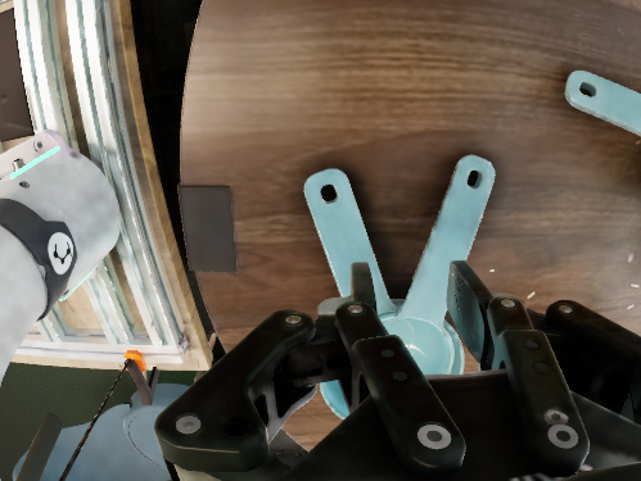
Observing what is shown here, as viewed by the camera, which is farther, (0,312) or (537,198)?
(0,312)

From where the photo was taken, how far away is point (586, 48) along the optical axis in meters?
0.163

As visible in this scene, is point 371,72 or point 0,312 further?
point 0,312

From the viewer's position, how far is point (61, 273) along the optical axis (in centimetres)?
33.2

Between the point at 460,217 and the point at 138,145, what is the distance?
0.381 m

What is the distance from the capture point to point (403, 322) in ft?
0.773

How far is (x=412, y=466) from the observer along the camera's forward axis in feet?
0.211

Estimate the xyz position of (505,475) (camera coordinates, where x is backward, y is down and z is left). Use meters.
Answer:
(-0.062, 0.043, -0.032)

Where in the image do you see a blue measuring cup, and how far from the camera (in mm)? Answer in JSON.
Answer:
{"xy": [339, 250], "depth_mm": 199}

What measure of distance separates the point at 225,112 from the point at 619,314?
0.971 feet

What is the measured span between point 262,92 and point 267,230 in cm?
7.0

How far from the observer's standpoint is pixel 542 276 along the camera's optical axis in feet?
0.756

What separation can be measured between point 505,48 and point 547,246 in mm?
119

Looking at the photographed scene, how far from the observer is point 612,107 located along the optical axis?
0.156 m

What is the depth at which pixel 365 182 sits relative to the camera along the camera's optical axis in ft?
0.663

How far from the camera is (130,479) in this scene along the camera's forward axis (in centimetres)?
150.8

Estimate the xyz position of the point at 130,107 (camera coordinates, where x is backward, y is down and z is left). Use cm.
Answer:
(-41.5, -14.4, 21.3)

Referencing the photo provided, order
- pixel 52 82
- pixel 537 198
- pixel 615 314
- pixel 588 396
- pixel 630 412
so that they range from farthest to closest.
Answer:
1. pixel 52 82
2. pixel 615 314
3. pixel 537 198
4. pixel 588 396
5. pixel 630 412
